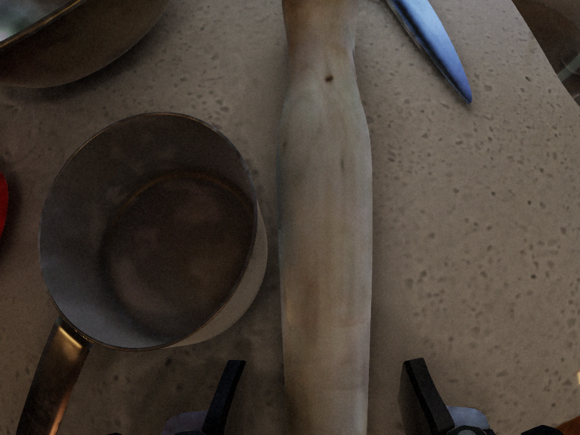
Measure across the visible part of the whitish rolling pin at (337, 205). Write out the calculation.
Actual size ≈ 3.5 cm
Opposite edges: (276, 205), (372, 205)
Size in the image = 372 - 276 = 96 px
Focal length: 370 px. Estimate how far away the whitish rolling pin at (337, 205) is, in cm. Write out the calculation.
Depth = focal length × actual size / size in the image = 370 × 3.5 / 96 = 13.5 cm
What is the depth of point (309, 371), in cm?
10.3
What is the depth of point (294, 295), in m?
0.115
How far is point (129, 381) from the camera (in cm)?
12.5
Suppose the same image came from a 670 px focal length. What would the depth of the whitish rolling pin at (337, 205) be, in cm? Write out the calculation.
Depth = focal length × actual size / size in the image = 670 × 3.5 / 96 = 24.4 cm
